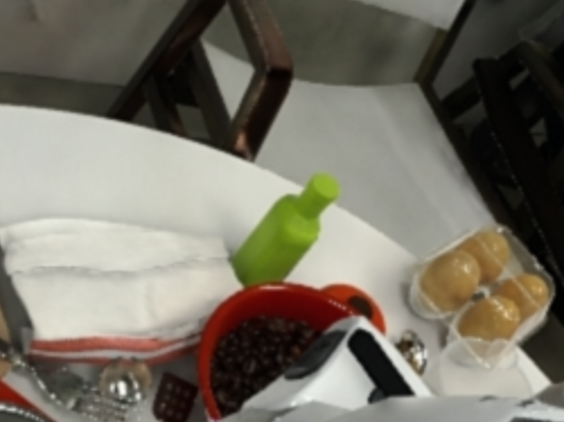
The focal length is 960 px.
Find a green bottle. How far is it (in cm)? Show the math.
Position in the image: (260, 260)
Endpoints: (265, 214), (308, 249)
Apparent span = √((308 − 265)² + (249 − 214)²) = 55 px
Actual span ≈ 4.1 cm
Distance from the camera = focal length × actual span / apparent span = 960 × 4.1 / 55 = 71.6 cm
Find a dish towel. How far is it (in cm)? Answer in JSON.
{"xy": [71, 310], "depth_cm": 60.3}
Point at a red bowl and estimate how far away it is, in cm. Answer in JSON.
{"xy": [235, 312], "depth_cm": 64.6}
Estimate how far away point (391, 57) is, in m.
1.855
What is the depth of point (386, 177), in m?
1.452
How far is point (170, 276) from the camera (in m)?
0.665
